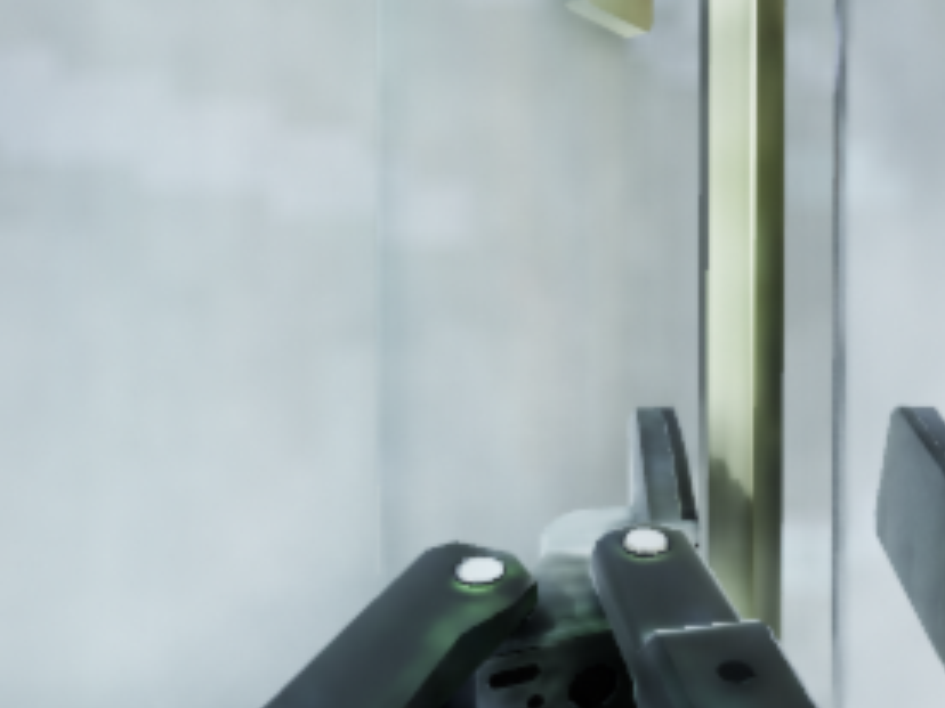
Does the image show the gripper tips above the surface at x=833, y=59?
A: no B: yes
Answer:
A
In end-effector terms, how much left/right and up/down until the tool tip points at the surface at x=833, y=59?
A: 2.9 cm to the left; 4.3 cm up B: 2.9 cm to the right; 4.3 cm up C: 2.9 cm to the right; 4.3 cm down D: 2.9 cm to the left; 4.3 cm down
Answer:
B
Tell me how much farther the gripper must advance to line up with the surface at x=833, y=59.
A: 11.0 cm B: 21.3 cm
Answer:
A
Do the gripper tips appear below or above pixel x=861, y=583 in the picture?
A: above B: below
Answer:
A
